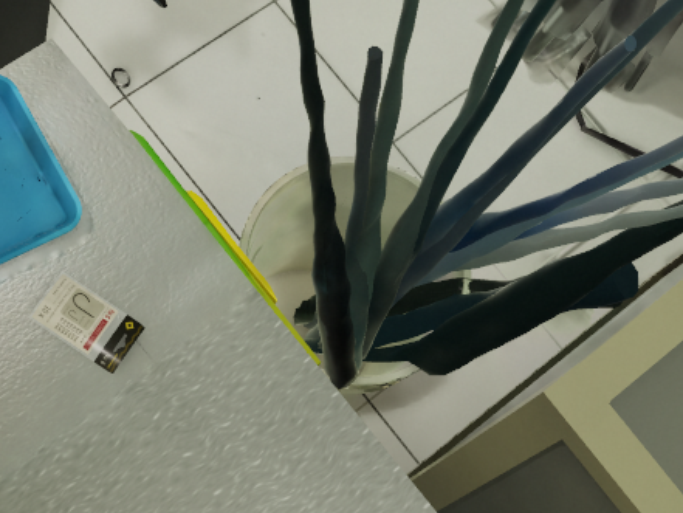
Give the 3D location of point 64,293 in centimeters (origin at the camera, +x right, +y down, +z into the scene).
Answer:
(-31.9, 4.3, 192.4)

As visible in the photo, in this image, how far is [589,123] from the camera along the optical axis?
2.998 meters

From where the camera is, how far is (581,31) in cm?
295.0

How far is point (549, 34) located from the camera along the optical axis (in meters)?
2.911

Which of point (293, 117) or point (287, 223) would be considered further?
point (293, 117)

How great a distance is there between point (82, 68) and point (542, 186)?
821 millimetres

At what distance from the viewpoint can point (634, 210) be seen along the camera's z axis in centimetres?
296.6

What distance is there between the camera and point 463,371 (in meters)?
2.808

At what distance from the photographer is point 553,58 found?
9.828 ft

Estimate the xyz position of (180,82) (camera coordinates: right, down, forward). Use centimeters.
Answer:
(-27.5, -29.6, 285.2)

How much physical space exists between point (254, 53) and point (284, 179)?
0.541 meters

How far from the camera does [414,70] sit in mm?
2955

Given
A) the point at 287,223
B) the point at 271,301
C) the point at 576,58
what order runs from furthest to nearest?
the point at 576,58
the point at 287,223
the point at 271,301

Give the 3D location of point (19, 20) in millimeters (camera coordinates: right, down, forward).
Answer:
(-467, -341, 2415)

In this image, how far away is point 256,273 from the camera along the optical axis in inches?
78.96

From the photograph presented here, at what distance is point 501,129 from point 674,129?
327mm

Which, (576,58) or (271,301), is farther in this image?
(576,58)

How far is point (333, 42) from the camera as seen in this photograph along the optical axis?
2.937 meters

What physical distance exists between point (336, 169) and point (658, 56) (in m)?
0.767

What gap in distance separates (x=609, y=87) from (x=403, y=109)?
38.6cm

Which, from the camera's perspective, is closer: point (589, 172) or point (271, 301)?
point (271, 301)

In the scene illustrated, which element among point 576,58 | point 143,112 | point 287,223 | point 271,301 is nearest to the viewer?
point 271,301

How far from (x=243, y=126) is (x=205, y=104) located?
7.6cm
